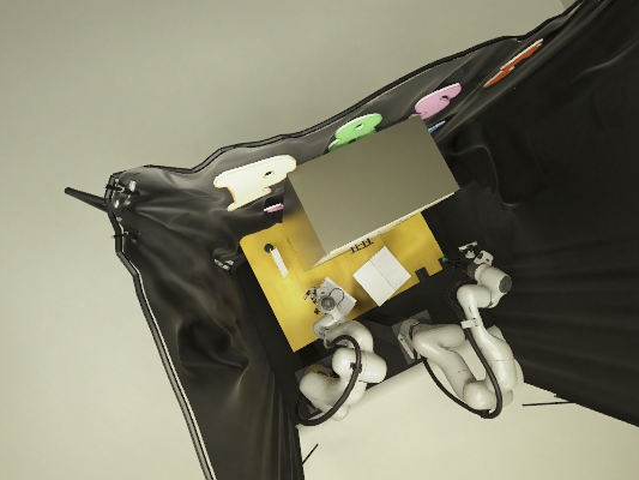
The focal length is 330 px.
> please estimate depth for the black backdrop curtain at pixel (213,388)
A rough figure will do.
Roughly 96 centimeters.
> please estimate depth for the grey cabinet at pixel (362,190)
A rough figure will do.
Roughly 116 centimeters.
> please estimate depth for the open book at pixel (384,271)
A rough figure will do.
Roughly 219 centimeters.
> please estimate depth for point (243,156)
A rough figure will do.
Roughly 95 centimeters.
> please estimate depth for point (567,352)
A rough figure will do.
Roughly 236 centimeters.
